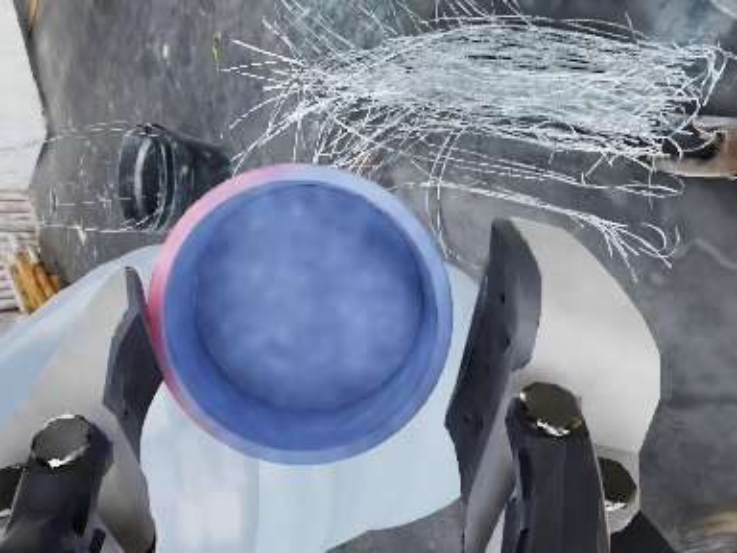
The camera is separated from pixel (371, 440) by 120 millimetres.
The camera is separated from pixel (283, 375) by 144 millimetres.
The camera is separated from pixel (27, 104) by 1381 millimetres.
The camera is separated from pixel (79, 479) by 72 millimetres.
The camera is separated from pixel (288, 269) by 141 millimetres.
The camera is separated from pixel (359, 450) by 120 millimetres.
